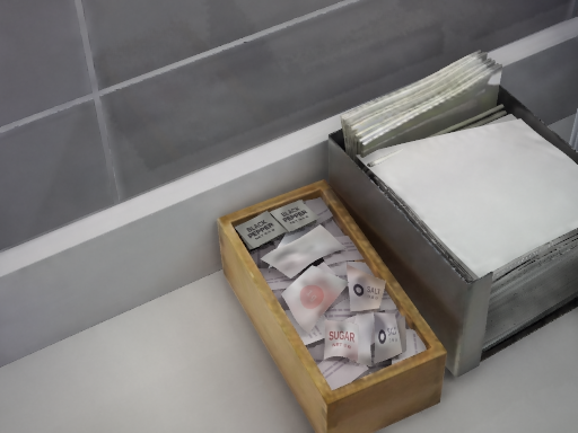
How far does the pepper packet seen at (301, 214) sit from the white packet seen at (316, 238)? 2.6 cm.
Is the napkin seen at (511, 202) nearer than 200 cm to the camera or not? Yep.
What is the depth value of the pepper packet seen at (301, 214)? 76.1 cm.
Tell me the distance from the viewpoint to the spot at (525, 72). 83.7 cm.
